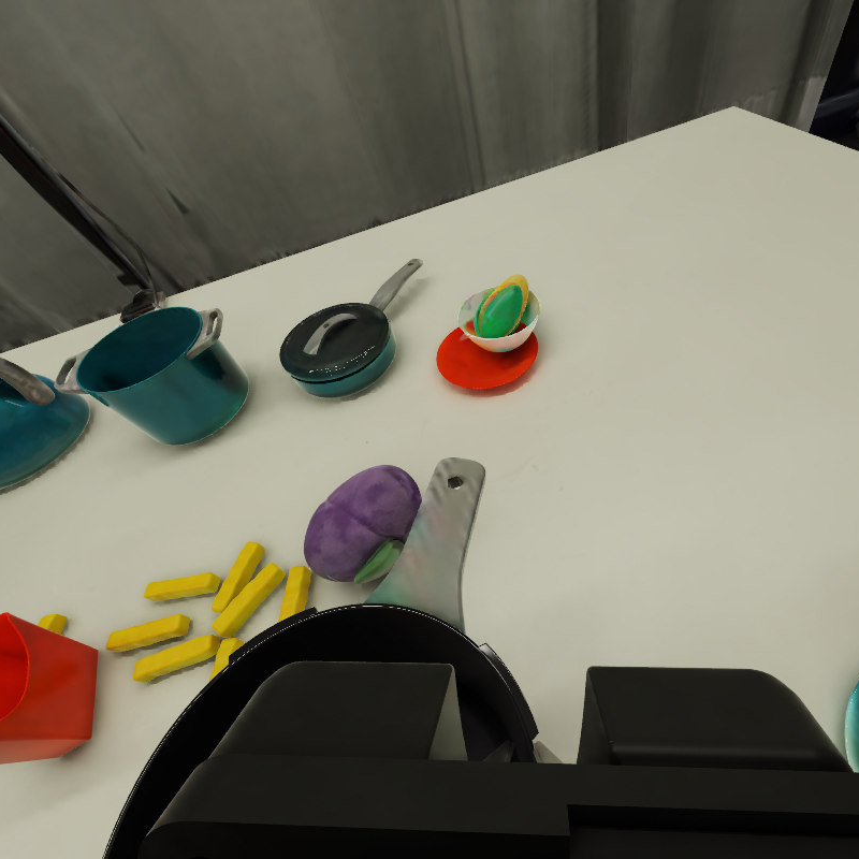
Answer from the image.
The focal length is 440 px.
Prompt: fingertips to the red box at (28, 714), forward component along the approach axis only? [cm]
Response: Around 7.9 centimetres forward.

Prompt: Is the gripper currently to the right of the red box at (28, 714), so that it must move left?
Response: yes

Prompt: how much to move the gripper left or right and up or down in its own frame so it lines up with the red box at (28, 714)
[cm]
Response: Move 27.2 centimetres left and 8.4 centimetres down.

